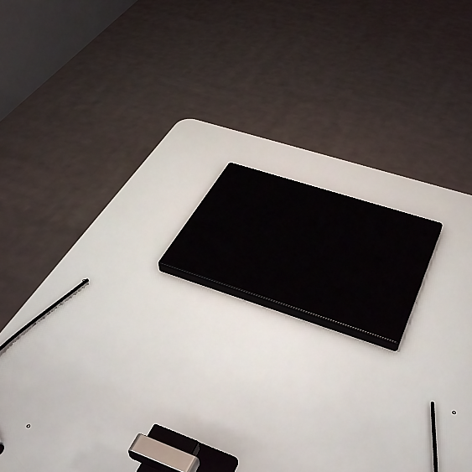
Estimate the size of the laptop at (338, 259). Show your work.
Physical size ≈ 37.8 cm
Edge pixels: (194, 210), (420, 287)
Apparent size = sqrt((420 - 194)^2 + (287 - 210)^2) = 239 px
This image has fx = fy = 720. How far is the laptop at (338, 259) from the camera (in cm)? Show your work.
Distance from the camera = focal length * physical size / apparent size = 720 * 37.8 / 239 = 113.9 cm
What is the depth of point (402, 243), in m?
1.130
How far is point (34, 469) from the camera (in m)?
0.892
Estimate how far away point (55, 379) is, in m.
0.981
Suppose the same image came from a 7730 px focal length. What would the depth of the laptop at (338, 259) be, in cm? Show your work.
Distance from the camera = focal length * physical size / apparent size = 7730 * 37.8 / 239 = 1222.6 cm
